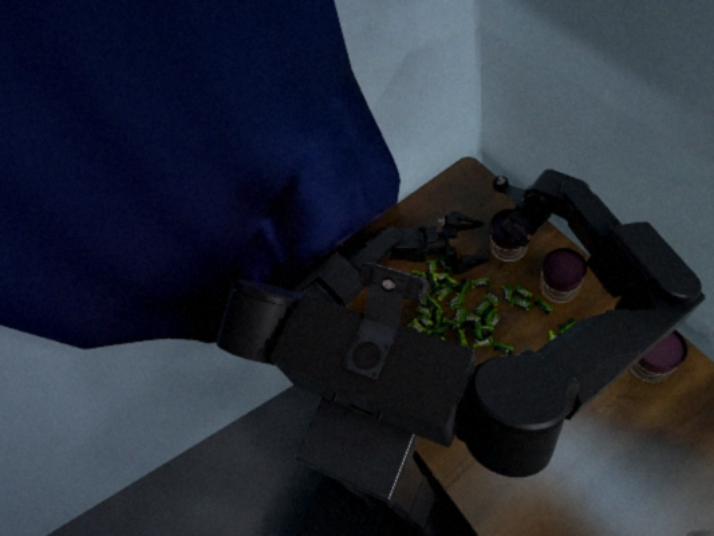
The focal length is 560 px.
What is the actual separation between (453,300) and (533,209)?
0.311m

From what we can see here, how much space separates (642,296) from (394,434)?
1.459 feet

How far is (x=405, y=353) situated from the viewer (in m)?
0.751

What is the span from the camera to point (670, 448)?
1.116 metres

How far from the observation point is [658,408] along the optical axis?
1.157 meters

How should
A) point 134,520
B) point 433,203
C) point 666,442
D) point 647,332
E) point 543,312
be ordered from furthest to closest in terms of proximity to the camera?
point 134,520 > point 433,203 > point 543,312 > point 666,442 > point 647,332

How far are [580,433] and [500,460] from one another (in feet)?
1.780

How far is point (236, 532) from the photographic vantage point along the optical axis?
1912 millimetres

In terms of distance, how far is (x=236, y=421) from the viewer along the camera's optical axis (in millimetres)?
2107

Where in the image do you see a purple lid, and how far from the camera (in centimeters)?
[557,263], 126.0 centimeters

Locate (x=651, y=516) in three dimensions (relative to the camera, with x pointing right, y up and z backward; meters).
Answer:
(0.558, -0.471, -1.066)

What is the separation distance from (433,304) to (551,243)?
332 millimetres

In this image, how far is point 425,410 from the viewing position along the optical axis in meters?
0.709

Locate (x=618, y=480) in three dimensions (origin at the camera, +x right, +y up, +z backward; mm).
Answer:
(514, -418, -1107)

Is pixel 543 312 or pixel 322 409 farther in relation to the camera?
pixel 543 312

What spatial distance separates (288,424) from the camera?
2.062 m

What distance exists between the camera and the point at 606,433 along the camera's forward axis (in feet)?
3.781
